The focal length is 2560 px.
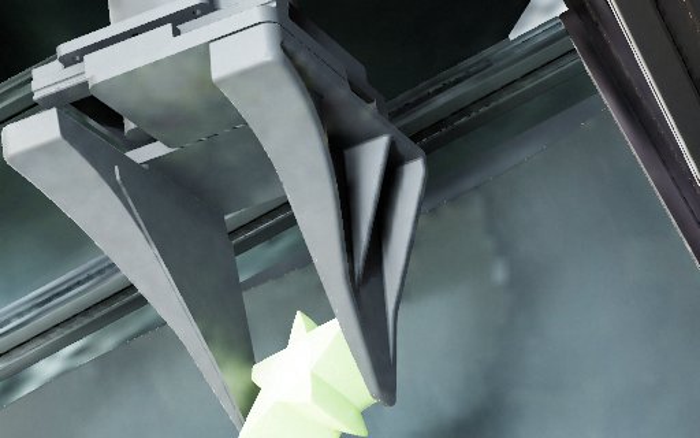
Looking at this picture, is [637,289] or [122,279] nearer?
[637,289]

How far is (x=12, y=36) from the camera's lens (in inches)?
47.43

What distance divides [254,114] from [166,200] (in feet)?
0.215

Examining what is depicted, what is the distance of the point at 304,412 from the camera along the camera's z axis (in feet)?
2.485

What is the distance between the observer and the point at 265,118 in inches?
28.38

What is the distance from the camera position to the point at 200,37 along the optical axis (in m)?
0.713

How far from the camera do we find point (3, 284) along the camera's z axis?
3.684 feet

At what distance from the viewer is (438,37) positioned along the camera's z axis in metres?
1.111

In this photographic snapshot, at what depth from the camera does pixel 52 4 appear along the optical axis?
1.198m

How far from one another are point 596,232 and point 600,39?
0.100 m

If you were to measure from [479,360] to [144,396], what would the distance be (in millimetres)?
149

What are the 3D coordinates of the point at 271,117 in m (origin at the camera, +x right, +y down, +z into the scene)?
(-0.022, -0.029, 0.720)

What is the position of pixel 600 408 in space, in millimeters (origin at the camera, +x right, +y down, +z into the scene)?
(89, 67, 906)

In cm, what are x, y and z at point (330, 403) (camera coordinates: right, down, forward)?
(-0.6, 5.4, 75.3)

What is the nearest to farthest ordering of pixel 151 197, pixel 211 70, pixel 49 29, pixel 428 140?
1. pixel 211 70
2. pixel 151 197
3. pixel 428 140
4. pixel 49 29

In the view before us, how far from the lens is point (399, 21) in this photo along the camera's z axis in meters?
1.133

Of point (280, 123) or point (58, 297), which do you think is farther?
point (58, 297)

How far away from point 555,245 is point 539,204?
27 millimetres

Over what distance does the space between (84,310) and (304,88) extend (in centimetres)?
37.4

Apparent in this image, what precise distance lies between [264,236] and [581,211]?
14.5 centimetres

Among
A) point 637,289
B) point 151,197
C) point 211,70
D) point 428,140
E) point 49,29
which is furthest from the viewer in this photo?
point 49,29

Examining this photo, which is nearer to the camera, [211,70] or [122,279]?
[211,70]

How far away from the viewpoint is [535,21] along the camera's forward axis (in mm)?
1054
